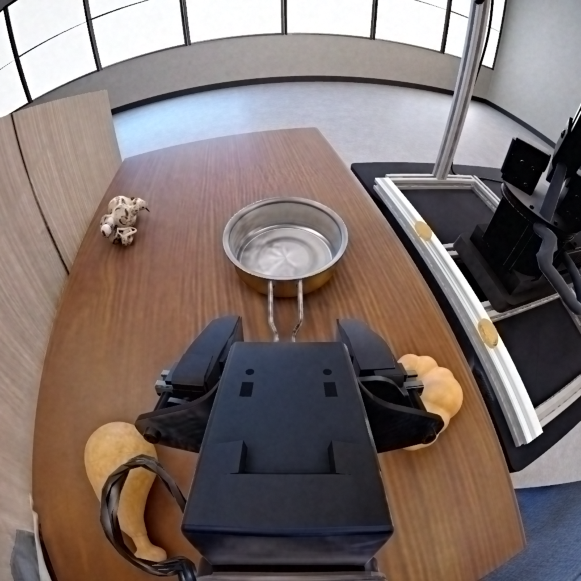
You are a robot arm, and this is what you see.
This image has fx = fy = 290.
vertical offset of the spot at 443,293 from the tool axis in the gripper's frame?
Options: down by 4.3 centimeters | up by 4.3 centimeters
down by 4.3 centimeters
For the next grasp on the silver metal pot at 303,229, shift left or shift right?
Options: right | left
right
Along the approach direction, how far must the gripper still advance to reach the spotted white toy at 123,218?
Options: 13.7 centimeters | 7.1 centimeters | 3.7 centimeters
13.7 centimeters
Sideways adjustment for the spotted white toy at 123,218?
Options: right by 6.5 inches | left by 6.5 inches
left by 6.5 inches
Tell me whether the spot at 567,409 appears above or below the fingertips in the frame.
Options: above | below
below
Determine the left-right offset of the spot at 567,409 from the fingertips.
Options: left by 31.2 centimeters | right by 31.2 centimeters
right by 31.2 centimeters
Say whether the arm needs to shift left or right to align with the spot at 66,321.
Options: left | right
left
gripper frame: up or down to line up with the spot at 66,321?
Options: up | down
down
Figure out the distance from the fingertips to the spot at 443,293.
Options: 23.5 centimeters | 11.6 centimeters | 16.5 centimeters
23.5 centimeters
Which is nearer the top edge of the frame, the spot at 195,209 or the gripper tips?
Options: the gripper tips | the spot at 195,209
the spot at 195,209
